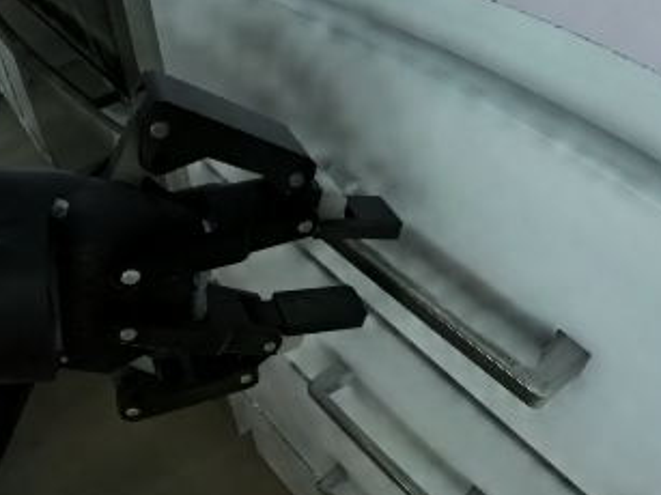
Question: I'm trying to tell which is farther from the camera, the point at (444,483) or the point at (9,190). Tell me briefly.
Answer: Probably the point at (444,483).

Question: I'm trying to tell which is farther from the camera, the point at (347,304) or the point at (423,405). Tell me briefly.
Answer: Probably the point at (423,405).

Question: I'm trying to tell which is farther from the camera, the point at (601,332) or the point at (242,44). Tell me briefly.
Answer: Probably the point at (242,44).

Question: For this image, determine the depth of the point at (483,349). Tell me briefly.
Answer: Its depth is about 204 mm.

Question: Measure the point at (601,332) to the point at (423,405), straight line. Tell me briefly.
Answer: Roughly 159 mm in a straight line.

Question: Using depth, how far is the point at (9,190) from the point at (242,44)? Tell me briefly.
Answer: That's roughly 172 mm.

